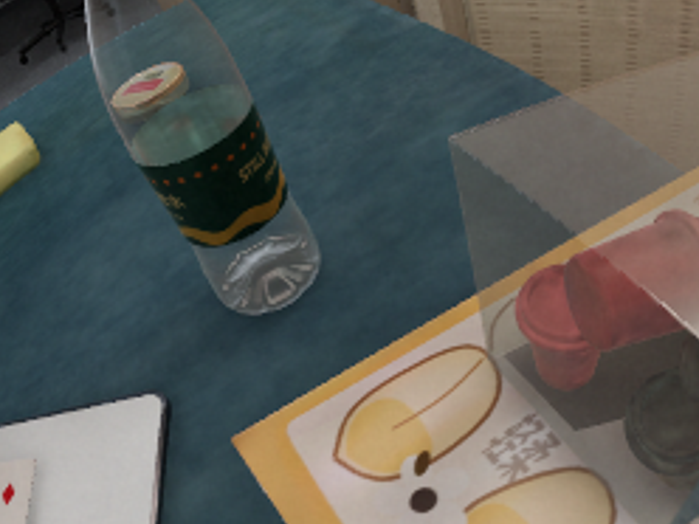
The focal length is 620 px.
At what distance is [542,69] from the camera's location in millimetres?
812

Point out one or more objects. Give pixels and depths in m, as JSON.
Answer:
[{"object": "clear plastic box", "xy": [689, 345], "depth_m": 0.090}, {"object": "clear water bottle", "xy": [167, 85], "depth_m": 0.235}]

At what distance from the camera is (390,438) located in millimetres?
183

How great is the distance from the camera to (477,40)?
0.819 meters

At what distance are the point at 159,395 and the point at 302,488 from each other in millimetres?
155

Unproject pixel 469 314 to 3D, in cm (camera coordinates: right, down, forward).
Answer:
(4.1, 1.7, 20.8)

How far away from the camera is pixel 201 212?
279 mm

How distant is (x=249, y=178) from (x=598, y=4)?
630mm

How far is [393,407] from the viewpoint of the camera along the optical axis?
0.626 ft

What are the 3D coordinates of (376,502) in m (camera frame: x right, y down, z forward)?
(0.007, 0.069, 0.170)

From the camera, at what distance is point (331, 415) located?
195mm

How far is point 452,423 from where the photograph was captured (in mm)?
181

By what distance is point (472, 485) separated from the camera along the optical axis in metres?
0.166
